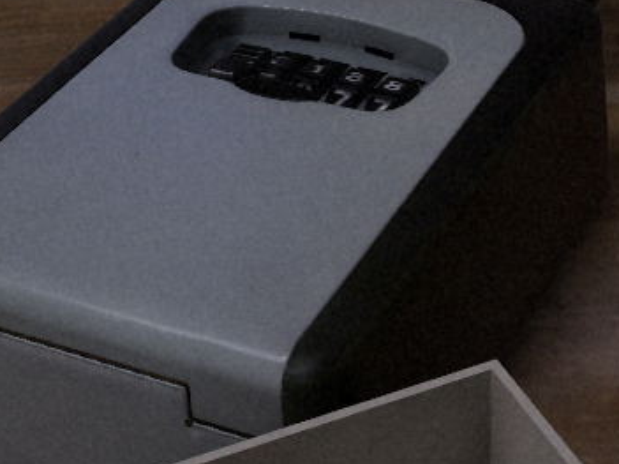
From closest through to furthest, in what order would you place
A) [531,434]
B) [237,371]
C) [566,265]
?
[531,434] → [237,371] → [566,265]

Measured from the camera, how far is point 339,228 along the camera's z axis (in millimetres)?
249

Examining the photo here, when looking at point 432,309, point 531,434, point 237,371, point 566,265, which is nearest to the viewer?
point 531,434

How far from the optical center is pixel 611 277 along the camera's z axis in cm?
30.2

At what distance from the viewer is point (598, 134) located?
1.013ft

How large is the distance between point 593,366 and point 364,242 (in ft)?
0.192

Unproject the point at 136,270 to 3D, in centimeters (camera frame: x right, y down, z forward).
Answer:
(-2.5, 0.6, 24.3)

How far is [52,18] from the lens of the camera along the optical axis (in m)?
0.391

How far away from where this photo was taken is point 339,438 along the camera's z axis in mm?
202

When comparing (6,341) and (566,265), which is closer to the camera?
(6,341)

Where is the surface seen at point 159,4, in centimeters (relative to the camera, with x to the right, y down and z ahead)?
(-2.7, -4.2, 30.8)

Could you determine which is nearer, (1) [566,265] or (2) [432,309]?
(2) [432,309]

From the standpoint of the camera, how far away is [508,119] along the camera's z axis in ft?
0.893

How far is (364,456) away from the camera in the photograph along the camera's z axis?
8.06 inches

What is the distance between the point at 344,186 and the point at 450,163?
0.017 meters

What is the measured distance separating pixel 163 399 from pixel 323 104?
2.49 inches

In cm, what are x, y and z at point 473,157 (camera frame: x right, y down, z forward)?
(2.6, -1.2, 26.3)

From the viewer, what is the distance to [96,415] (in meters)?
0.248

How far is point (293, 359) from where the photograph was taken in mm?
226

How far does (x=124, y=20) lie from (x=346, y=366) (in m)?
0.102

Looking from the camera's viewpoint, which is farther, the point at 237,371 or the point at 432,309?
the point at 432,309

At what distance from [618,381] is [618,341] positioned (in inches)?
0.41
